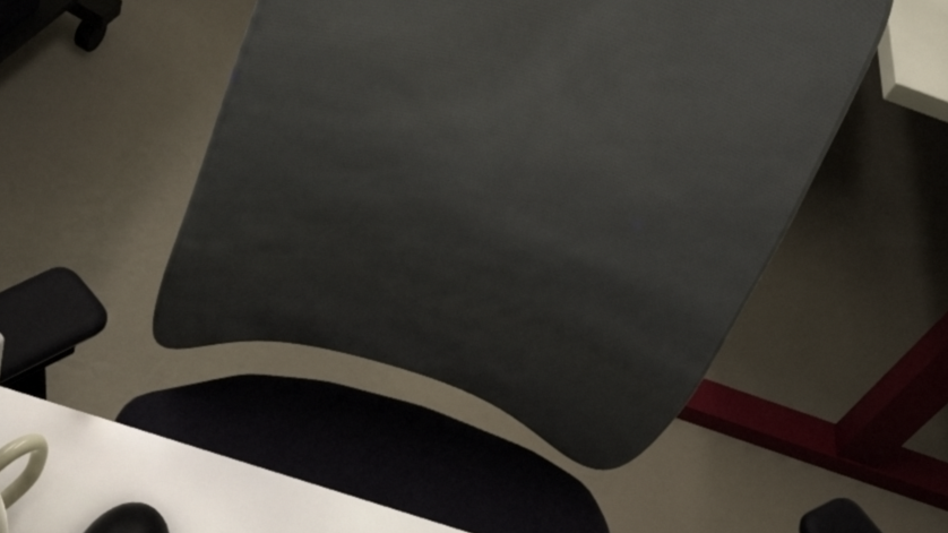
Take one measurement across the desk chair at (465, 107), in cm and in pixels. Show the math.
Physical span ~ 44.5 cm
Edges: (245, 33), (792, 219)
Span in the image = sqrt((792 - 245)**2 + (219 - 33)**2) = 578 px
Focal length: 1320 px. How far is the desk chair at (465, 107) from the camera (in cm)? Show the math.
Distance = focal length * physical span / span in the image = 1320 * 44.5 / 578 = 101.6 cm
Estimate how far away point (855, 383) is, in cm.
224.2
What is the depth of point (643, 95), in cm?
100.5
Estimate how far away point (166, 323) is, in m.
1.198
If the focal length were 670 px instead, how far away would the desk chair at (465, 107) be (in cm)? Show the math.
Distance = focal length * physical span / span in the image = 670 * 44.5 / 578 = 51.6 cm
